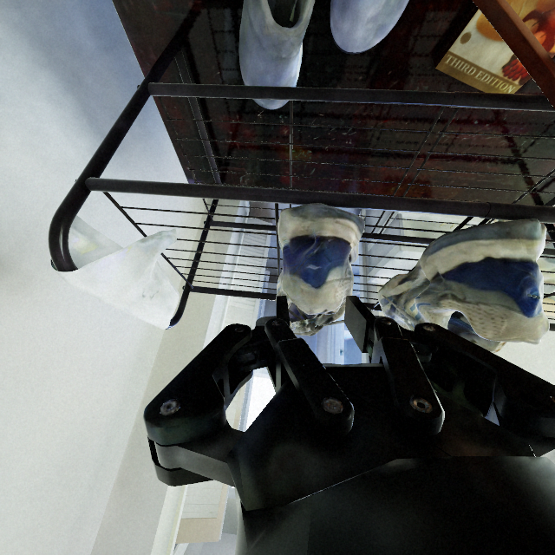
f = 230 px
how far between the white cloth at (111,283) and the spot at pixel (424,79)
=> approx 55.3 cm
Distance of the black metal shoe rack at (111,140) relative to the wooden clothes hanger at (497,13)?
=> ~41.9 cm
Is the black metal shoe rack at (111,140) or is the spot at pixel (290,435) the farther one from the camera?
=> The black metal shoe rack at (111,140) is the farther one.
